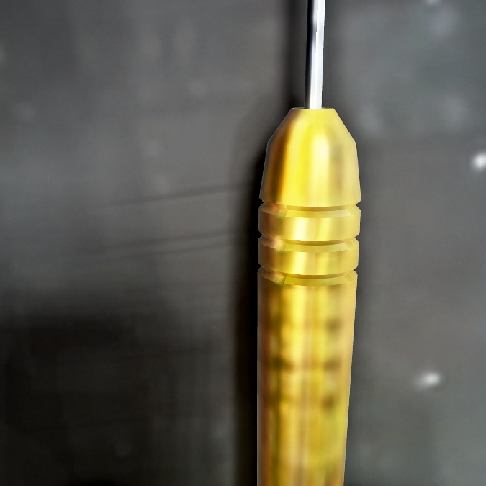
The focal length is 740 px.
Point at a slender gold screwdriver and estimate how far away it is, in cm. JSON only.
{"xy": [316, 220], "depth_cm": 7.4}
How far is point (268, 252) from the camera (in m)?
0.08
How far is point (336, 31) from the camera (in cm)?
8.1
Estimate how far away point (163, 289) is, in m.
0.09
